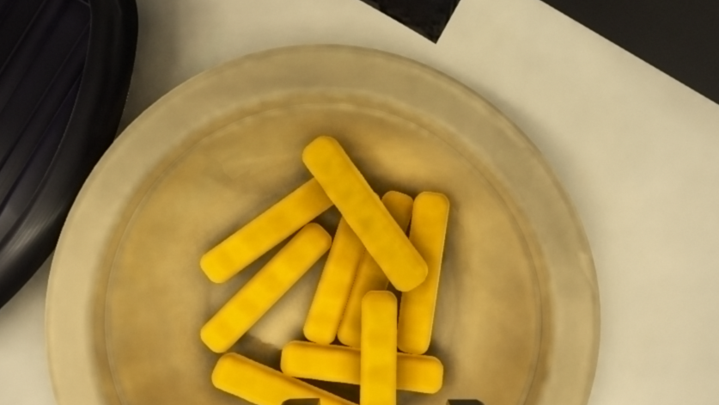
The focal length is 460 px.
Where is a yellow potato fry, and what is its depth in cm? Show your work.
Location: (377, 403)
Edges: (360, 381), (395, 381)
Apparent size = 395 - 360 = 35 px
True size ≈ 1.1 cm
Distance = focal length × true size / apparent size = 460 × 1.1 / 35 = 14.5 cm
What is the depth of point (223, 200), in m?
0.163
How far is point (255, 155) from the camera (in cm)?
15.5
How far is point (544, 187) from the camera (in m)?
0.132
